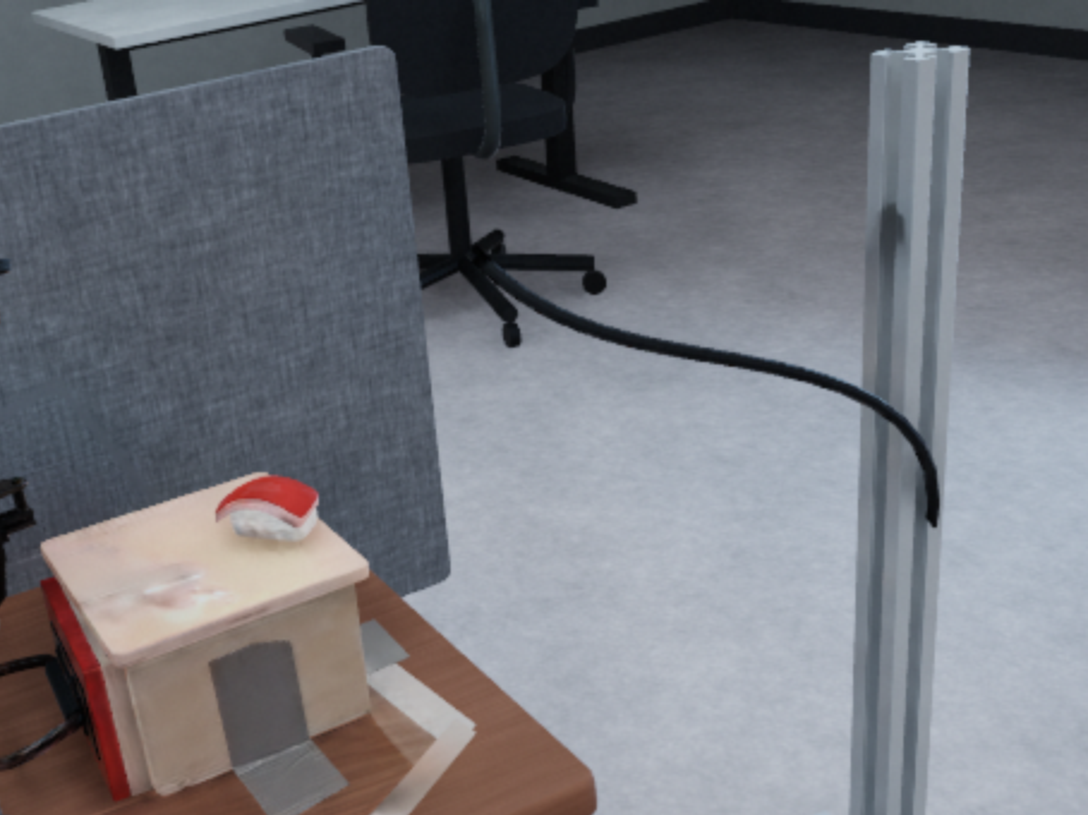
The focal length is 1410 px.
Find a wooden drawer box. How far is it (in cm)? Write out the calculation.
Pixel: (295, 655)
Endpoints: (132, 697), (354, 592)
Apparent size = sqrt((354 - 132)**2 + (697 - 592)**2) = 246 px
Actual size ~ 13.8 cm
Distance = focal length * actual size / apparent size = 1410 * 13.8 / 246 = 79.1 cm
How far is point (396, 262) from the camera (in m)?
1.08
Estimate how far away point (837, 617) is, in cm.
207.7
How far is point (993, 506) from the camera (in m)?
2.31
